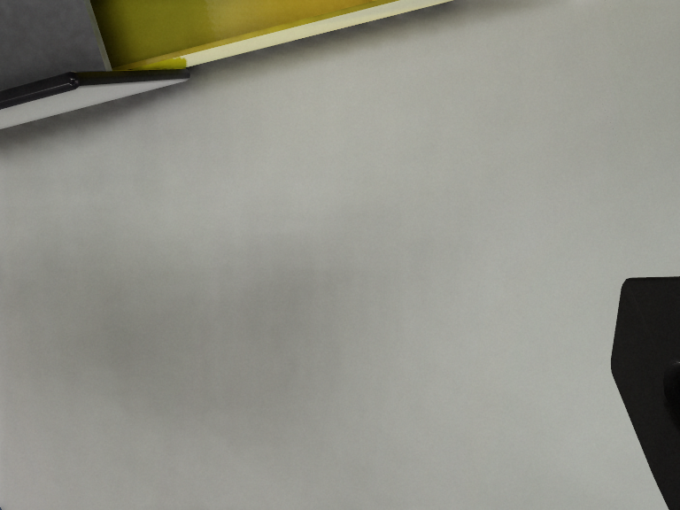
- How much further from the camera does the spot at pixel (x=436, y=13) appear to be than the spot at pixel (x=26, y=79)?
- Something like 38 mm.
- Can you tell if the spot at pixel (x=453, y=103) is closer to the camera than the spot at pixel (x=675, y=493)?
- No
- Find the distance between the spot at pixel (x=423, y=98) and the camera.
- Looks like 227 mm.
